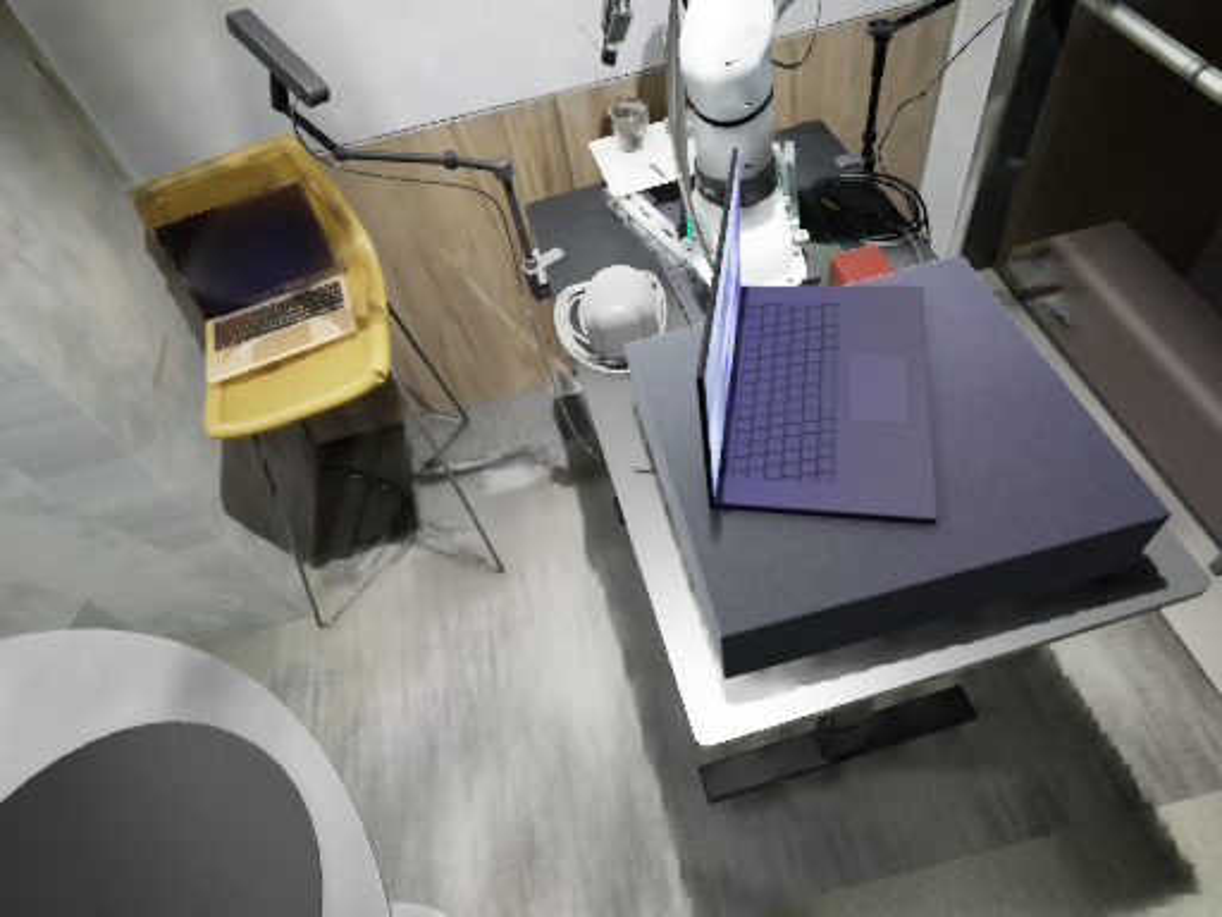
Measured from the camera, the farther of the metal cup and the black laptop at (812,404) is the metal cup.
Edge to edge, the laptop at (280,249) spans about thirty-one centimetres.
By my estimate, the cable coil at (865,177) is one hundred thirty-four centimetres from the camera.
